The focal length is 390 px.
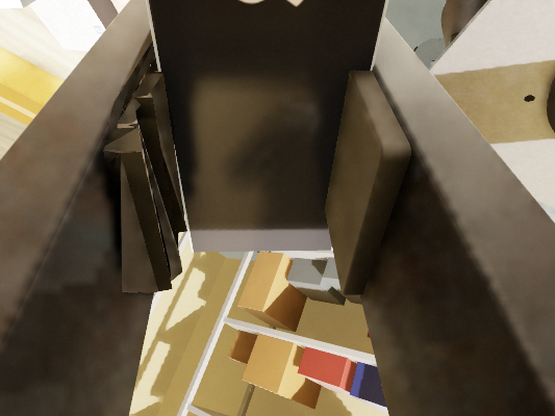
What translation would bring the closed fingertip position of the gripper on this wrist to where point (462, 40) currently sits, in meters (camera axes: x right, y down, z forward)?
(0.230, -0.177, 0.391)

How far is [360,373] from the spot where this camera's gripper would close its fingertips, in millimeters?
1588

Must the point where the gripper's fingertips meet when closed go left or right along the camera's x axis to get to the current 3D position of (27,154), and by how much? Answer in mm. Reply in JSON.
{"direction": "left", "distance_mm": 18}

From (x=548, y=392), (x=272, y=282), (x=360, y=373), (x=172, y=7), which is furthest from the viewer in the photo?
(x=272, y=282)

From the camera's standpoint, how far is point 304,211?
7.1cm

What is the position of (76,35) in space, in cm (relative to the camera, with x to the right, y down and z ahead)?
(-23.8, -20.4, 45.5)

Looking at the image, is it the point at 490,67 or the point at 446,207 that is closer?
the point at 446,207

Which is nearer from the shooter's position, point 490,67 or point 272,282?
point 490,67

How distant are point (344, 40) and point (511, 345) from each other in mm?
40

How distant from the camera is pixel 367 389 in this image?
144.0 centimetres

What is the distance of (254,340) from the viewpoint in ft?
6.248

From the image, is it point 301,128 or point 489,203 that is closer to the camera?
point 489,203

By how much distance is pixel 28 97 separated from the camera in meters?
0.581

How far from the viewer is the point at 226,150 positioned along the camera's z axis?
0.199ft

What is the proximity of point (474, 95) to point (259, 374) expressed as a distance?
1521mm

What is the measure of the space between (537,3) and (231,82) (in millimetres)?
494

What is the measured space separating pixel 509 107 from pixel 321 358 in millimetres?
1314

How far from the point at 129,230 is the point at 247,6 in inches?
1.17

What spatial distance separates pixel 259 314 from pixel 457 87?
1.659 meters

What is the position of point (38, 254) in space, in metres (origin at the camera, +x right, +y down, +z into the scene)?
(-0.017, 0.003, 0.027)

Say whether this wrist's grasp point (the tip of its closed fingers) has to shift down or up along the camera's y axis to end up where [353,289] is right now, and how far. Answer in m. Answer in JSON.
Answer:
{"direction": "down", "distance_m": 0.040}

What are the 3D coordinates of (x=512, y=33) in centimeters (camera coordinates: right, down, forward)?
(26.9, -20.0, 44.4)

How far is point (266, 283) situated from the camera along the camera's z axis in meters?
1.971

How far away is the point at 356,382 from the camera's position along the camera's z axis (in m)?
1.477

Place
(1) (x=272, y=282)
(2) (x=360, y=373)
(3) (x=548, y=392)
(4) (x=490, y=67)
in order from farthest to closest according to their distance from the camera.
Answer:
(1) (x=272, y=282) → (2) (x=360, y=373) → (4) (x=490, y=67) → (3) (x=548, y=392)

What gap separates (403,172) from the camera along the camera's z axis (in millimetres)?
41

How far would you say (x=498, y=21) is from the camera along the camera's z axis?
438 millimetres
